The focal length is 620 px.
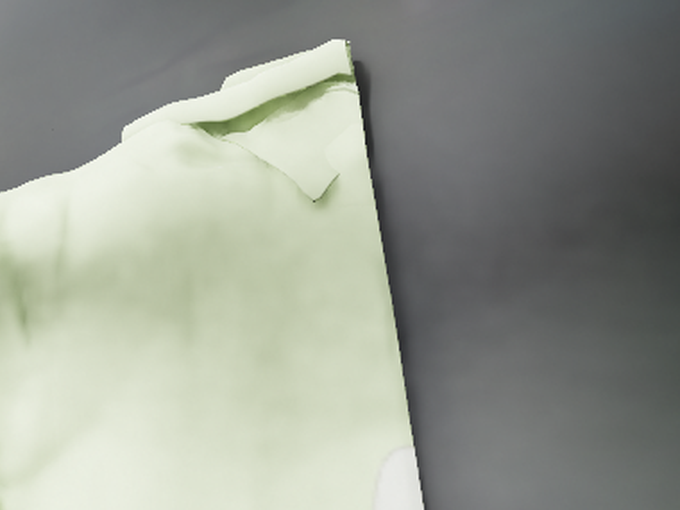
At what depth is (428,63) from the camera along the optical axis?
1.052ft

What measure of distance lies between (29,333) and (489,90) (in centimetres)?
24.0

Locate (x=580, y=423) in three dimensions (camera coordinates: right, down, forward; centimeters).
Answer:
(7.7, 5.6, 22.1)

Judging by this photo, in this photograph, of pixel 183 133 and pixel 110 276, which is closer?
pixel 110 276

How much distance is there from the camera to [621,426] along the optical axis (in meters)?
0.217

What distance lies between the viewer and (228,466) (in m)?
0.232

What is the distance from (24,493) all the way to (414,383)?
186 millimetres

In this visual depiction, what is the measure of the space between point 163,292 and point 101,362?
4.4 cm

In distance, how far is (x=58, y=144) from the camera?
39.8 centimetres

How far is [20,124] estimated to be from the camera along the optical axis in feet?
1.395

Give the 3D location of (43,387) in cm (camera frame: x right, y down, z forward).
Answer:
(-14.0, 6.2, 27.0)

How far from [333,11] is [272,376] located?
0.213 meters

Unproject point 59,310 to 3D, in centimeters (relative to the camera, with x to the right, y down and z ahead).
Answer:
(-13.8, 2.6, 28.7)

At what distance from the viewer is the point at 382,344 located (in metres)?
0.245

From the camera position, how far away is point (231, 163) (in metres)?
0.315

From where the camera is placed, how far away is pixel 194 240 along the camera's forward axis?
0.942 feet

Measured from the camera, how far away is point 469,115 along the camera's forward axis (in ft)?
0.977

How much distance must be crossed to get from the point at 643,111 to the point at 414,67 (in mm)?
99

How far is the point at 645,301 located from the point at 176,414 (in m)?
0.174

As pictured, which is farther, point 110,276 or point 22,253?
point 22,253
